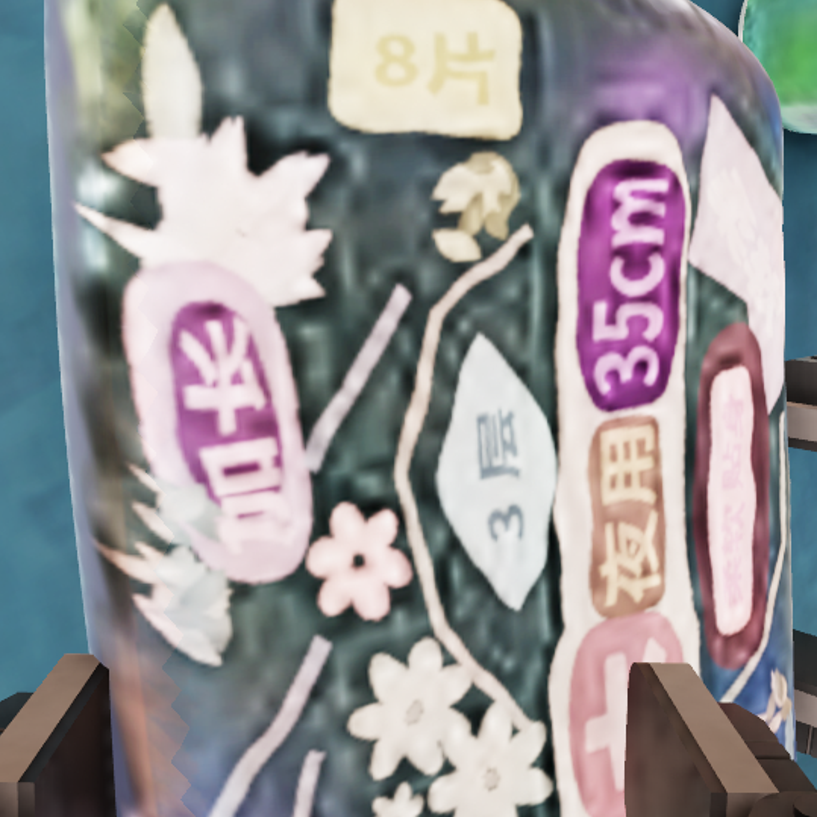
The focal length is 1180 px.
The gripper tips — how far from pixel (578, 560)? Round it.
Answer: About 3 centimeters
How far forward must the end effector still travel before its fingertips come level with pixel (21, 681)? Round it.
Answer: About 12 centimeters
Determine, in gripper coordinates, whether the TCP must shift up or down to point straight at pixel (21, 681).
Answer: Down
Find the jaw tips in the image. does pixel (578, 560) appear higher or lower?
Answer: Higher
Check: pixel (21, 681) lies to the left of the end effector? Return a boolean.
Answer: True
